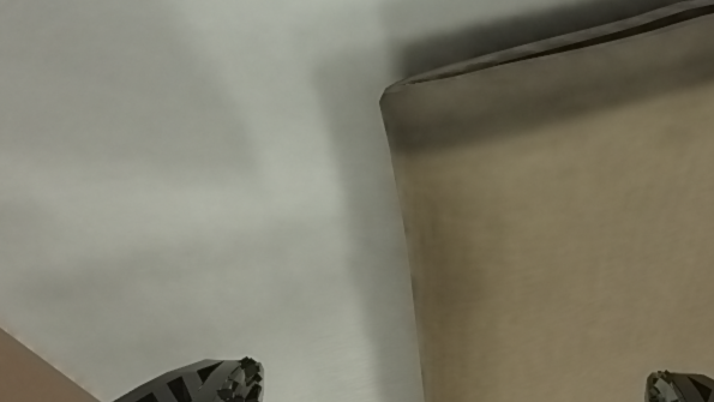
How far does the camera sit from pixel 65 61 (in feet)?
0.368

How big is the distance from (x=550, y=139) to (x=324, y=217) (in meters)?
0.029

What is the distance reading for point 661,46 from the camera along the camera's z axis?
11.6 centimetres

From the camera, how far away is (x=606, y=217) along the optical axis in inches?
5.56

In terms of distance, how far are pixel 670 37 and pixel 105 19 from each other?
0.042 m

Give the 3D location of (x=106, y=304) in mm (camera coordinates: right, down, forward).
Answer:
(-24, 10, 153)

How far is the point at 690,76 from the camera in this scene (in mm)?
121

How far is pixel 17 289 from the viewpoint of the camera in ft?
0.477

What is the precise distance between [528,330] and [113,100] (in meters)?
0.062

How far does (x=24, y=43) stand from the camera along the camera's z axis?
109mm

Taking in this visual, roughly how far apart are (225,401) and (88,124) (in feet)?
0.080

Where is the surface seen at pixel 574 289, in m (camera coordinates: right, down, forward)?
(0.022, 0.009, 0.156)

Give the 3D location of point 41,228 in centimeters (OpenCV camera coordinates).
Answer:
(-2.7, 0.2, 13.5)

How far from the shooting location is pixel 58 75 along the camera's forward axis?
0.113 m

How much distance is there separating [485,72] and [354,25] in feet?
0.034

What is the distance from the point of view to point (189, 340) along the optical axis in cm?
16.6

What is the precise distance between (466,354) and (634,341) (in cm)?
2.3

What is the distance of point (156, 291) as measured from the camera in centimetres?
15.2
